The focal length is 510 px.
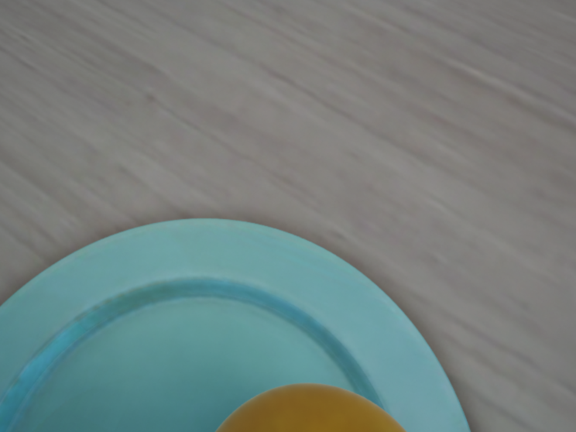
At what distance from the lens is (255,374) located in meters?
0.231

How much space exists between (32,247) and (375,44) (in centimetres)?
22.9

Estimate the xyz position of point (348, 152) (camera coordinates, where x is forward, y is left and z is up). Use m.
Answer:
(0.285, -0.034, 0.035)

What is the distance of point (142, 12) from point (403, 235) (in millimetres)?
221

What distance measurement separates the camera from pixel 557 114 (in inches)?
11.49

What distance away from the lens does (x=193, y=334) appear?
0.239 metres

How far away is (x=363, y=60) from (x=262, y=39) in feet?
0.211

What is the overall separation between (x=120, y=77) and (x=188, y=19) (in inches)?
2.33

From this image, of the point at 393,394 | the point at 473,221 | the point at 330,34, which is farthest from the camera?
the point at 330,34

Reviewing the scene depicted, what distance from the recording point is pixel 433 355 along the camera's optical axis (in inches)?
8.80

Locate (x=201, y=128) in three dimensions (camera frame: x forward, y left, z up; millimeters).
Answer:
(294, 50, 50)

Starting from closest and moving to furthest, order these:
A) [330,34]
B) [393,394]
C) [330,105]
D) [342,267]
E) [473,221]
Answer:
1. [393,394]
2. [342,267]
3. [473,221]
4. [330,105]
5. [330,34]

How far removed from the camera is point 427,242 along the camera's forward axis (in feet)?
0.857

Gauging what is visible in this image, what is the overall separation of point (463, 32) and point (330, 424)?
0.275 metres

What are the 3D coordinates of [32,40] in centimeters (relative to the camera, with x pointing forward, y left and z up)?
(32.6, 16.3, 11.2)

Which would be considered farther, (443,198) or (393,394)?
(443,198)

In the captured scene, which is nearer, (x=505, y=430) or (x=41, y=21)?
(x=505, y=430)

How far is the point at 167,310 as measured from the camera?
0.802ft

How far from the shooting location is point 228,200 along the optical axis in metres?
0.274

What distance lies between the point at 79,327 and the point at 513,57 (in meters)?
0.285

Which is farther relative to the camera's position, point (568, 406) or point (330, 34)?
point (330, 34)

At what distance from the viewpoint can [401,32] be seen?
32.1 centimetres

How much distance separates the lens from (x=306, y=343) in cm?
23.6
